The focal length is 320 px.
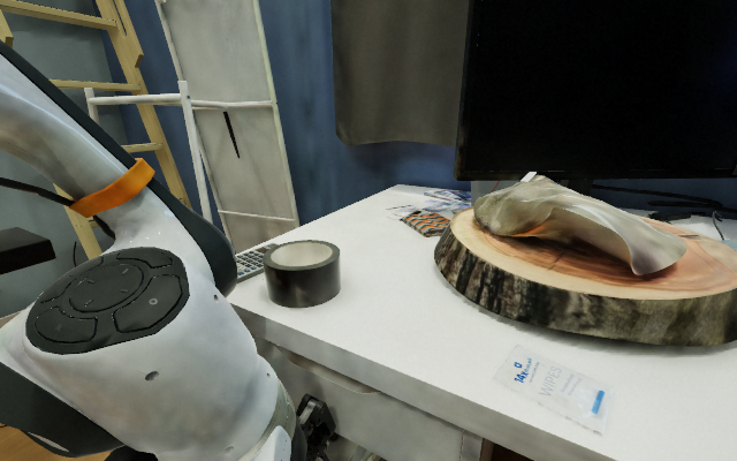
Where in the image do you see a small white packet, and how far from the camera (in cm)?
(589, 410), 25.1 cm

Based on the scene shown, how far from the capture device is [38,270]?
1.59 m

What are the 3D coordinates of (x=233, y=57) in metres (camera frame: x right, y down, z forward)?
(-0.416, -0.532, 0.991)

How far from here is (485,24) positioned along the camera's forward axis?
1.678 feet

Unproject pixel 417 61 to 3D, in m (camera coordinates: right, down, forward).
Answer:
(0.121, -0.418, 0.800)

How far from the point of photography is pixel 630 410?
254 mm

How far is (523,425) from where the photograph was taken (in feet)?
0.81

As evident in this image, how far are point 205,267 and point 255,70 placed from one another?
0.90 metres

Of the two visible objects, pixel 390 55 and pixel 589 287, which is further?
pixel 390 55

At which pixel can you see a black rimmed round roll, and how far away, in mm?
(287, 273), 372 mm

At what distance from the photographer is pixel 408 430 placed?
1.104ft

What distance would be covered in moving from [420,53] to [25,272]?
80.25 inches

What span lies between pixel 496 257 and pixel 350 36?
770mm

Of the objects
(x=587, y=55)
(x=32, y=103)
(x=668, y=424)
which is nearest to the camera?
(x=32, y=103)

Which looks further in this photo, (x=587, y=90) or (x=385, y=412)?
(x=587, y=90)

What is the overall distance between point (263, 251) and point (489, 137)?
436 millimetres

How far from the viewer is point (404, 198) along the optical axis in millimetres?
886

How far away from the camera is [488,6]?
50.3cm

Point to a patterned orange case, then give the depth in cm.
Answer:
(422, 226), 62.5 cm

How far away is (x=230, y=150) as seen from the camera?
116.0 cm
